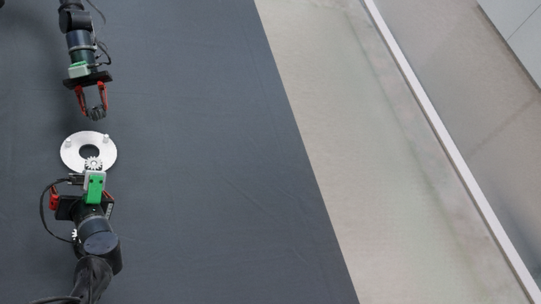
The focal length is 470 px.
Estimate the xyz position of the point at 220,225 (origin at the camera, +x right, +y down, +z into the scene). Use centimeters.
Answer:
(-13.2, 19.3, 123.0)

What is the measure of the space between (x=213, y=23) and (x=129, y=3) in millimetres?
296

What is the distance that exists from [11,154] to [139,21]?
65.1cm

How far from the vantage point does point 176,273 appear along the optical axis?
1.11m

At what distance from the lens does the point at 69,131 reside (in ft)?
4.07

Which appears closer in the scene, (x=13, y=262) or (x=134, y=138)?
(x=13, y=262)

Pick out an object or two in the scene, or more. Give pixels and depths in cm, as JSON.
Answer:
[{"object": "round metal plate", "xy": [69, 153], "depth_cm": 119.3}, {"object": "gear", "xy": [99, 112], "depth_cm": 114.3}]

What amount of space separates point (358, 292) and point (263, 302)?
128.1 cm

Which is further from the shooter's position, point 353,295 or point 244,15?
point 244,15

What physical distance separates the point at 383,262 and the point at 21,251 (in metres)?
1.87

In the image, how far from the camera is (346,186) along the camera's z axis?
8.815 feet

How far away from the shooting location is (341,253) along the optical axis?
131.0 centimetres

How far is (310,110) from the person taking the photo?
2960 mm

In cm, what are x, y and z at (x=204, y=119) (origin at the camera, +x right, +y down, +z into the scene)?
(-20.0, -10.0, 142.6)

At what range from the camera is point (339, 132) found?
2.93 metres

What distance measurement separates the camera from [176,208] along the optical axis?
1215 mm

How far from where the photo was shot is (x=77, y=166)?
118.0cm

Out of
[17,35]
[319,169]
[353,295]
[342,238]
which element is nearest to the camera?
[353,295]
